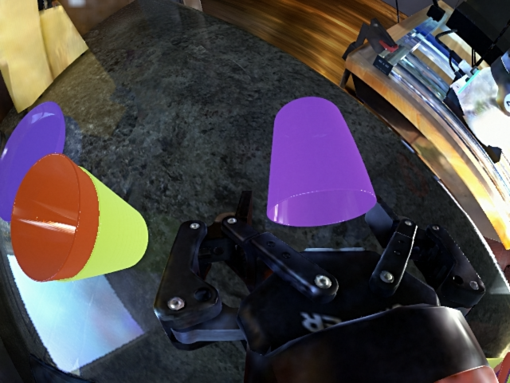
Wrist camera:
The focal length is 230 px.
the move, not forward, that aims the claw at the point at (472, 96) (mm)? Just the number. Count right and down as positive. 361, -125
What's the approach-axis offset to the point at (472, 96) from the fingertips (mm)? Just the number. 182
vertical gripper-frame offset to the point at (482, 103) (mm)? Just the number. Use signs: + is down. -116
relative position of the point at (482, 73) wrt fingertips in gripper coords
Answer in mm. Just the number. Positive means right and down and forward. 369, -174, 165
How much further along its pointing direction must the tool tip go to reach the level of the point at (482, 103) (mm)? Just the number. 155
Gripper needs to go left or right to reach the point at (482, 103)? right
